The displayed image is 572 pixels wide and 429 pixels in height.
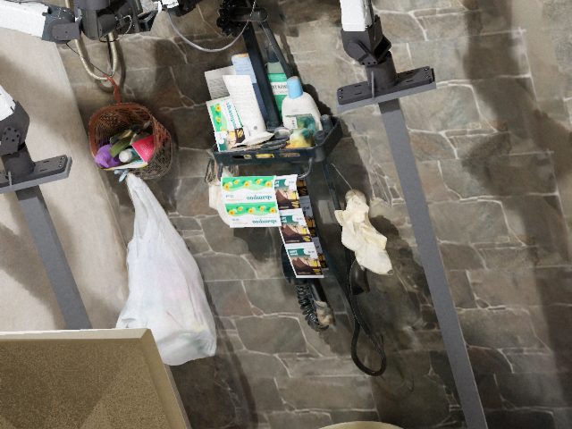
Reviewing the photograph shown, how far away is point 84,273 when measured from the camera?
4.397 metres

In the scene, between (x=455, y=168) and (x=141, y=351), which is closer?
(x=141, y=351)

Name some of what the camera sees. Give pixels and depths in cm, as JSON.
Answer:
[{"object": "conditioner sachet strip", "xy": [293, 196], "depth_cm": 405.8}, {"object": "white tubes", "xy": [242, 96], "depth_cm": 412.7}, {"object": "beige bath cloth", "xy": [354, 219], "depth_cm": 412.5}, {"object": "green shampoo sachet strip", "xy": [242, 211], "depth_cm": 412.8}, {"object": "white plastic bag", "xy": [151, 258], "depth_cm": 430.0}]

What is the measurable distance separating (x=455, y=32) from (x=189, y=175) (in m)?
0.823

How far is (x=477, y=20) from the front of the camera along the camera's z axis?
389.3 cm

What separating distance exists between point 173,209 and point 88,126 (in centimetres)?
29.5

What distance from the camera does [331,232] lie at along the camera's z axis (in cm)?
433.5

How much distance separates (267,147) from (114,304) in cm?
69.5

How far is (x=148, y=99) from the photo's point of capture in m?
4.320

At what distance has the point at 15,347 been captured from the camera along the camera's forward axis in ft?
7.047

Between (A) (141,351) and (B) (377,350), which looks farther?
(B) (377,350)

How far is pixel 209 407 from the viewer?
478.7 cm

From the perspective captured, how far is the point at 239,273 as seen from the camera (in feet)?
14.789

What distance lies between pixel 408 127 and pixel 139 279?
2.461 ft

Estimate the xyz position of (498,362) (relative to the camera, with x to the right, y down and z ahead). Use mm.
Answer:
(515, 359, 4365)

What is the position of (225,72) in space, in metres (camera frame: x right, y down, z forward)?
(-0.140, -0.329, 4.184)

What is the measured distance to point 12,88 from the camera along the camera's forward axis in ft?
13.654

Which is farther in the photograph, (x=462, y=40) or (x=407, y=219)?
(x=407, y=219)
